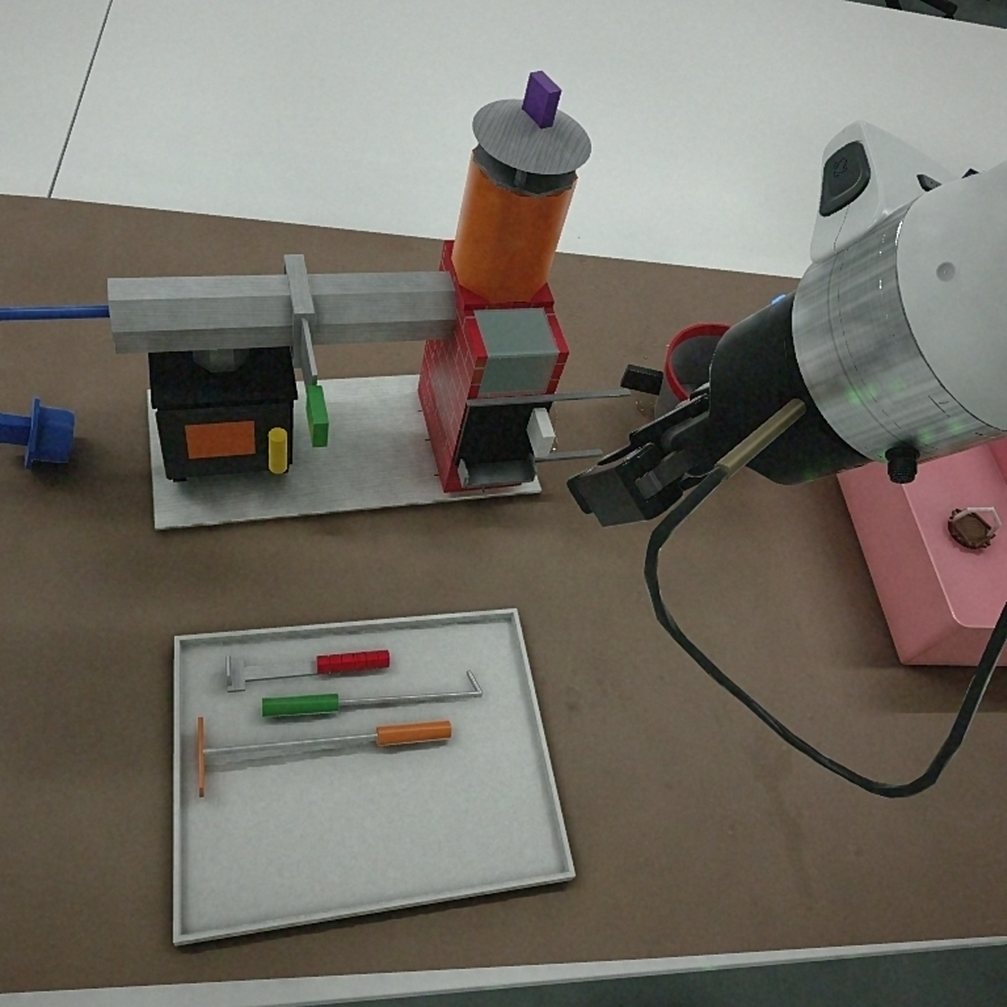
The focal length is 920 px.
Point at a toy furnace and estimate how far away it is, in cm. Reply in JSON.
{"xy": [230, 350], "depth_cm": 76.1}
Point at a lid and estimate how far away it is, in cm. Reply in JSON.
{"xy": [548, 150], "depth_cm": 66.7}
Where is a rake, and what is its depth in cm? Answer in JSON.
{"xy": [404, 730], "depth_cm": 73.6}
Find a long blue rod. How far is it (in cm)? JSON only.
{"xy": [32, 311], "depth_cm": 71.7}
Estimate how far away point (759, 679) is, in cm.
85.1
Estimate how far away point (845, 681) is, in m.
0.869
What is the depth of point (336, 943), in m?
0.659
